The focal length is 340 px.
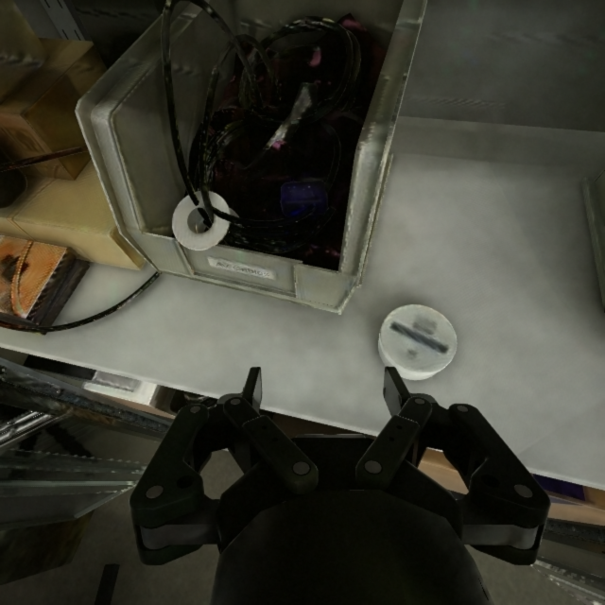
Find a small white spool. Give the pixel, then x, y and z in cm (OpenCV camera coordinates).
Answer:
(188, 229), at (-9.4, -6.1, 27.9)

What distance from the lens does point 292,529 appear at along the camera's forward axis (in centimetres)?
7.9

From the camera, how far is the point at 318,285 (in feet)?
0.90

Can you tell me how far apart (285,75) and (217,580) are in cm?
39.2

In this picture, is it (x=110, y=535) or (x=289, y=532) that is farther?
(x=110, y=535)

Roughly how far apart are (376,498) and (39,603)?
5.291ft

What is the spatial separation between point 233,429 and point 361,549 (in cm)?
10.1

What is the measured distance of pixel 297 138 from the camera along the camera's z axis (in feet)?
1.02

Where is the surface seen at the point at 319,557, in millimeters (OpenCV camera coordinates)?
(4, 54, 71)

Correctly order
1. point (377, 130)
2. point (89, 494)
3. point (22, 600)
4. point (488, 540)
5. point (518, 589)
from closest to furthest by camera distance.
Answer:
point (488, 540) → point (377, 130) → point (89, 494) → point (518, 589) → point (22, 600)

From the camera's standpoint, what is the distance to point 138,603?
106.7 centimetres

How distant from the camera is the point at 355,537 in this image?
0.243 feet

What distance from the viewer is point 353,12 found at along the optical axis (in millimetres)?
319

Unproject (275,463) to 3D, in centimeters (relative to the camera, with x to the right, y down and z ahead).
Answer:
(-1.0, 5.9, 12.3)

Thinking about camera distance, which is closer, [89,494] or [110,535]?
[89,494]

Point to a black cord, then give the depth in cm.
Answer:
(11,327), 31.2 cm

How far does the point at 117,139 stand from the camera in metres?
0.24

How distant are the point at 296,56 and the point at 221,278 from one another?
9.41 inches

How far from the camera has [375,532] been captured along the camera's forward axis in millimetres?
75
